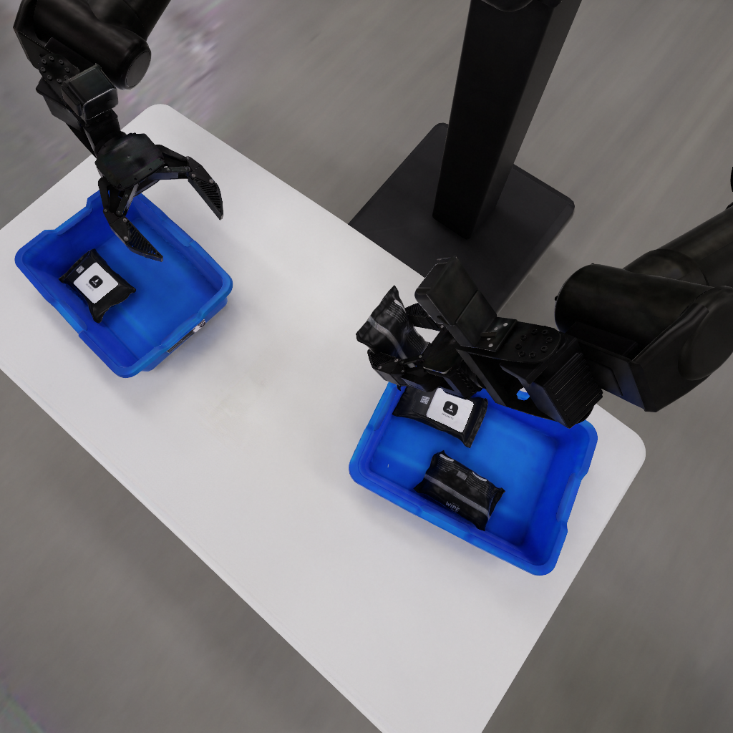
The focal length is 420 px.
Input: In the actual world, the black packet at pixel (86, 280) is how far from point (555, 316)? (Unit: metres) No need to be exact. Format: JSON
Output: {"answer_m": 0.77}
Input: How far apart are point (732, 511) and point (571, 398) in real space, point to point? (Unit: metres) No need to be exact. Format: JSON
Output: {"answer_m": 1.52}
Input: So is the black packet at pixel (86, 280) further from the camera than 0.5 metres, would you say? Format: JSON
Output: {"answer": true}
